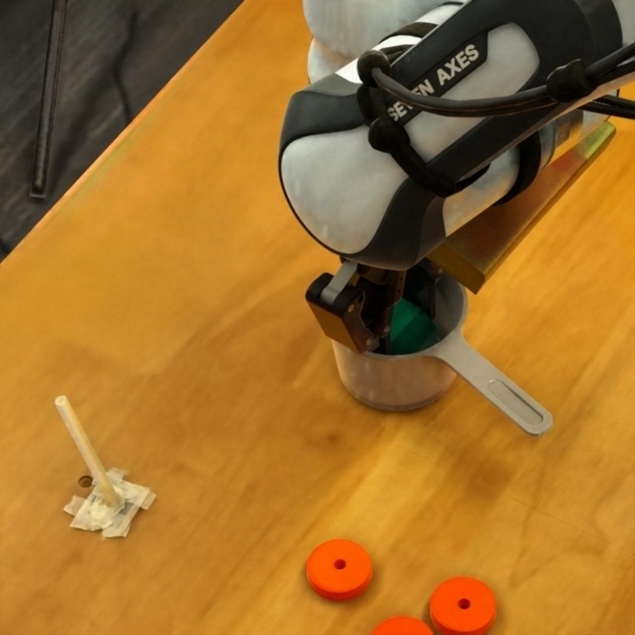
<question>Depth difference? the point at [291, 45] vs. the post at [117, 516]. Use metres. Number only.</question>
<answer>0.26</answer>
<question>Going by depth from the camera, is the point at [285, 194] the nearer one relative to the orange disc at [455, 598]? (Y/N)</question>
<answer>Y</answer>
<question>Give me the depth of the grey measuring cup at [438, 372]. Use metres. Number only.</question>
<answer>1.34</answer>
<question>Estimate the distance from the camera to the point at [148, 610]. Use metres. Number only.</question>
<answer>1.28</answer>
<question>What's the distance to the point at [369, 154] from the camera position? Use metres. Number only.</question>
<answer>1.02</answer>
